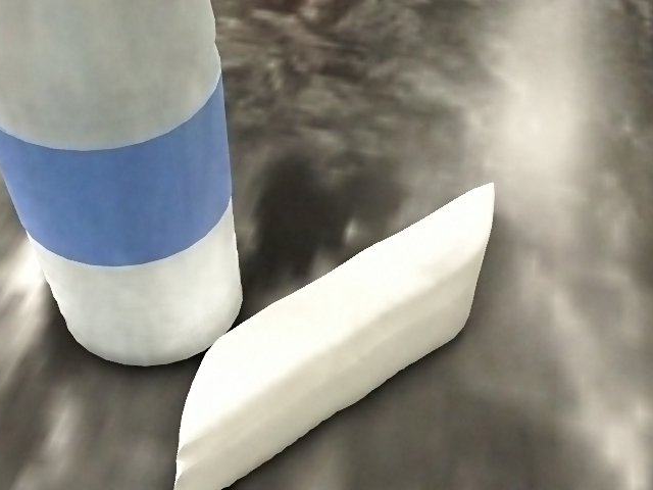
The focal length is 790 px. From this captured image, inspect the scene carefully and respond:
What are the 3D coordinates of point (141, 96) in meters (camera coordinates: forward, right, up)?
(0.189, -0.044, 0.035)

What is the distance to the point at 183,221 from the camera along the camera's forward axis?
0.233 metres

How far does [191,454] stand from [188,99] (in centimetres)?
11.7

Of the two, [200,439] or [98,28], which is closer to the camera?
[98,28]

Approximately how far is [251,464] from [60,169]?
12.2 cm

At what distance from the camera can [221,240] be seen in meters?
0.264

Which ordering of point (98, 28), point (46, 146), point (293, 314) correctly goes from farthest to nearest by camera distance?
point (293, 314), point (46, 146), point (98, 28)

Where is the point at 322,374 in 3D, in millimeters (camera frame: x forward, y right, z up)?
(273, -1, -44)

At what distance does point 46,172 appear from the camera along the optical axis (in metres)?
0.207

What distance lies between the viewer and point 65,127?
0.192 meters

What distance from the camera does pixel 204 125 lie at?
21.4 cm

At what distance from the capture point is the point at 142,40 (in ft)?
0.589

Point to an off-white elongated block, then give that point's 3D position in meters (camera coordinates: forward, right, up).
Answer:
[405, 279], at (0.289, 0.029, -0.013)

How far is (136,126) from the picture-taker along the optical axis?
0.643ft

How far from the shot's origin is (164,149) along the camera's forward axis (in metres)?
0.206

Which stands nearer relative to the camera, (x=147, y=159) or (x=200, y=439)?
(x=147, y=159)

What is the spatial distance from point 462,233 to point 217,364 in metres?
0.106

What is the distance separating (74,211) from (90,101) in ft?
0.142
